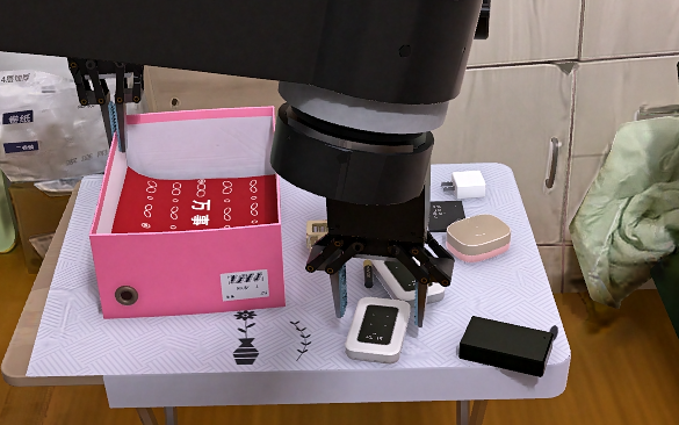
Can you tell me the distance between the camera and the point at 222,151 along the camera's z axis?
1.29 meters

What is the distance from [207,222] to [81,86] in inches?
8.64

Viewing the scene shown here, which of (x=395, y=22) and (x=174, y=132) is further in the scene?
(x=174, y=132)

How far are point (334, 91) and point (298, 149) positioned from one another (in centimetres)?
3.7

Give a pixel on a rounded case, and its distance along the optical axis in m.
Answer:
[469,232], 1.154 m

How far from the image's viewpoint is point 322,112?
0.42 meters

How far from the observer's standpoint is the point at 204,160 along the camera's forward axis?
1.30 meters

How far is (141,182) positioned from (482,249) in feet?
1.44

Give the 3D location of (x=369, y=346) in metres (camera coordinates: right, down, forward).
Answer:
(0.030, 0.135, 1.003)

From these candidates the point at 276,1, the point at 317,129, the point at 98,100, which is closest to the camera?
the point at 276,1

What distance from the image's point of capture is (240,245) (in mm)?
1038

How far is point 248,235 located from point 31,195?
1.33 m

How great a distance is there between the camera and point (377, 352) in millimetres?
996

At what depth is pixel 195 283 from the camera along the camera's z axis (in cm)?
105.9

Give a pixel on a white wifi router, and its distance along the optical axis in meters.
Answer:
(385,345), 1.004 meters

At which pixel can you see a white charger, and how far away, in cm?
[461,182], 126.5 cm

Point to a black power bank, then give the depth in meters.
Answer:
(521,346), 0.990 meters

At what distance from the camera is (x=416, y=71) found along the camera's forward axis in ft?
1.35

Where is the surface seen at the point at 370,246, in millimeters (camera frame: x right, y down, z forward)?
(30, 33, 959)

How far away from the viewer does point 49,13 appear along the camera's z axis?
1.260 feet

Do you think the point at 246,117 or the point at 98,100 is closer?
the point at 98,100
